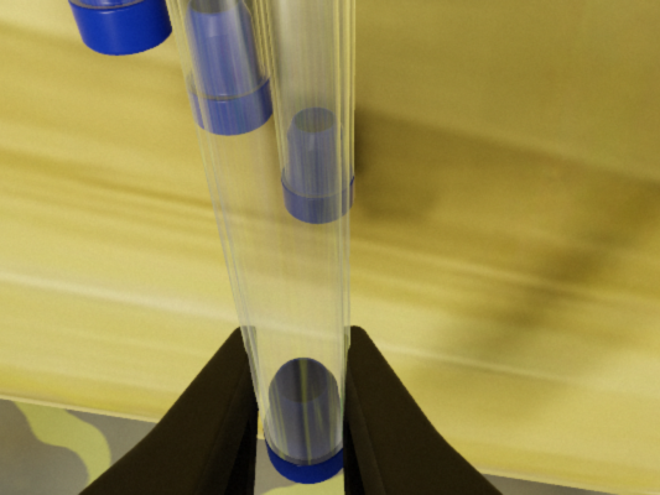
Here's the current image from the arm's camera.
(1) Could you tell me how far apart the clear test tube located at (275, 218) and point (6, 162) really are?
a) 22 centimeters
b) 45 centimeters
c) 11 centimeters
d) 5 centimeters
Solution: c)
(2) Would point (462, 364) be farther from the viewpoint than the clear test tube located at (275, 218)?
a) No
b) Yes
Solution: b)
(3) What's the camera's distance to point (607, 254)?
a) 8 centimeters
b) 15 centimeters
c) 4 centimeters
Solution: b)
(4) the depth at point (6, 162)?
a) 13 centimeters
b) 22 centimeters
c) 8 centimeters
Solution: a)
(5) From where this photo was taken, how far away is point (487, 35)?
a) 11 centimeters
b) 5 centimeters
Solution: a)
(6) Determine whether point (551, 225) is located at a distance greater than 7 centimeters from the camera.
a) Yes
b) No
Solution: a)
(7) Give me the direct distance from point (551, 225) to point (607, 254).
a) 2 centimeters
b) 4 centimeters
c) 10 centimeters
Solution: a)
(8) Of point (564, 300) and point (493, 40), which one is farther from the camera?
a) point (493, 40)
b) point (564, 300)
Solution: b)
